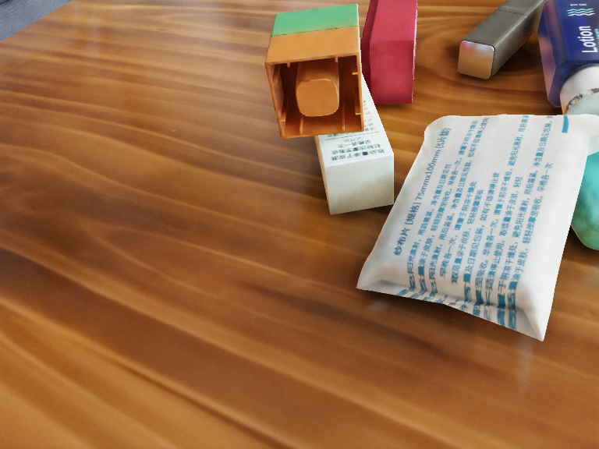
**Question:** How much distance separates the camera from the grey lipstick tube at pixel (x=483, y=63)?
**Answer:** It's 23 cm away.

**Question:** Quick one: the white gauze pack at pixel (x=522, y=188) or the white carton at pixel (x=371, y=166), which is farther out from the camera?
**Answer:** That would be the white carton.

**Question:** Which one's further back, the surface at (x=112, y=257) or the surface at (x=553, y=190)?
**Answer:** The surface at (x=112, y=257), it's more distant.

